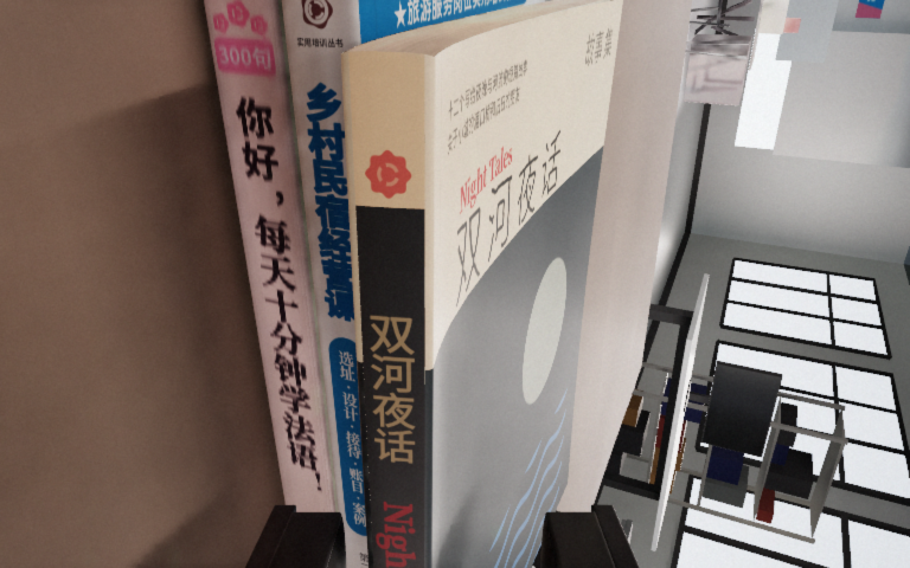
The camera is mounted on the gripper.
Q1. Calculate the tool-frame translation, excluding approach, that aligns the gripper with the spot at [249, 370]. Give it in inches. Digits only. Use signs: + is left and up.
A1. (1.8, 1.3)

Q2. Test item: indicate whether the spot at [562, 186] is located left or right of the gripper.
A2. right

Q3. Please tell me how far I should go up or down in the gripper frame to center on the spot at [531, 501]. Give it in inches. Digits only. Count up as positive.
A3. -1.7

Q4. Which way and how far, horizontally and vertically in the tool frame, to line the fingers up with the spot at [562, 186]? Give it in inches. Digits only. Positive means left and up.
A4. (-1.4, 2.9)

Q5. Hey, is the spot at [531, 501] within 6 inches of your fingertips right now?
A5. yes

